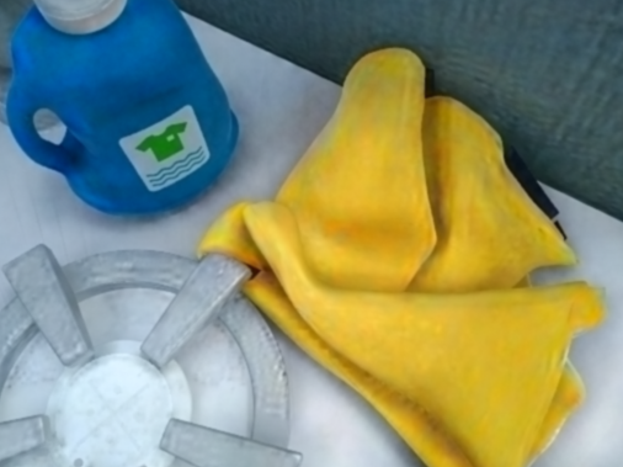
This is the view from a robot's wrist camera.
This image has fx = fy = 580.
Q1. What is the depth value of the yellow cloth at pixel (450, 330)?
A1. Roughly 19.9 centimetres.

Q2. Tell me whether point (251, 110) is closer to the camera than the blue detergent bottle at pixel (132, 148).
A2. No.

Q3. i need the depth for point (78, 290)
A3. The camera is 23.1 centimetres from point (78, 290).

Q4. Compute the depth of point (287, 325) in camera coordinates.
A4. I'd estimate 22.0 centimetres.

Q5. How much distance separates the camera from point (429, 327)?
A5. Roughly 19.9 centimetres.

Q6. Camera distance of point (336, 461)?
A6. 21.6 centimetres or so.

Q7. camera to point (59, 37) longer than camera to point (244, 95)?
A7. No.

